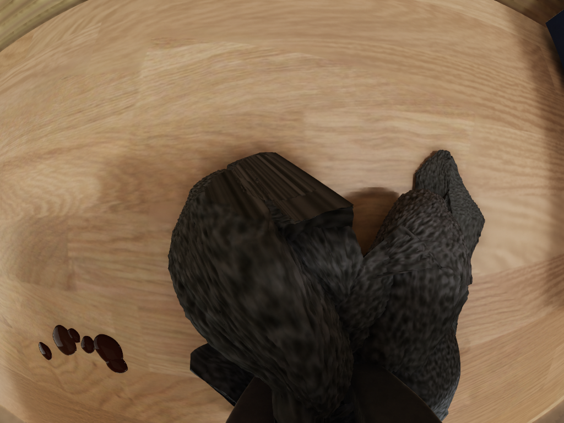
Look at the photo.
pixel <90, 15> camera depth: 13.5 centimeters
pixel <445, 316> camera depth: 7.6 centimeters
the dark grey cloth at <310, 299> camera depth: 6.0 centimeters
